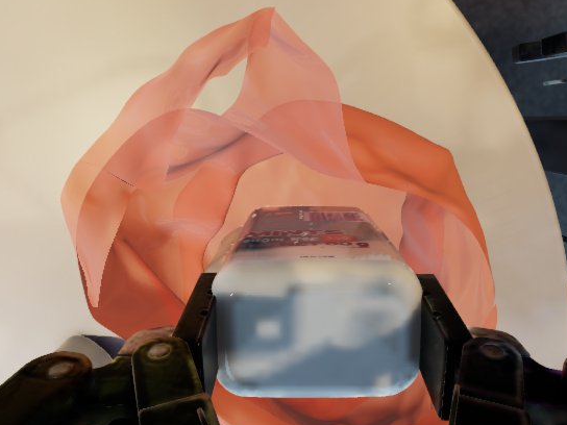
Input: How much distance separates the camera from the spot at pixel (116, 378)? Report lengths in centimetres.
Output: 10.2 cm
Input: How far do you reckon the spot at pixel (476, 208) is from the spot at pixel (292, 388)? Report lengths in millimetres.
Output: 261 mm
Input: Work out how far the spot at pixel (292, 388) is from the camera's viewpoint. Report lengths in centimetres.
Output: 13.2 cm
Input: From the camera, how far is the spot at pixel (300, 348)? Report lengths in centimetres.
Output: 13.0 cm
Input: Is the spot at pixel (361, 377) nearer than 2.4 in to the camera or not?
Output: no
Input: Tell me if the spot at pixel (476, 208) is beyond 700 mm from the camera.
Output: no
